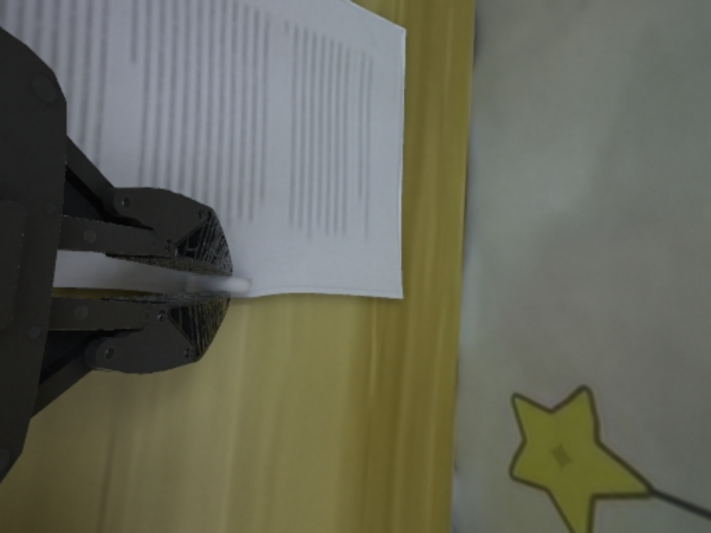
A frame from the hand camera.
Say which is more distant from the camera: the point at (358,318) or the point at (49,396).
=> point at (358,318)
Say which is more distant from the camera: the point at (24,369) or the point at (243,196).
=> point at (243,196)
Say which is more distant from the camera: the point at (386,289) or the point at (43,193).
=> point at (386,289)
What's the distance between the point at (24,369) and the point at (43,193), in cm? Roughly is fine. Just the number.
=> 3
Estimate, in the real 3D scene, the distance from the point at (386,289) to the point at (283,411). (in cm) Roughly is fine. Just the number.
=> 11
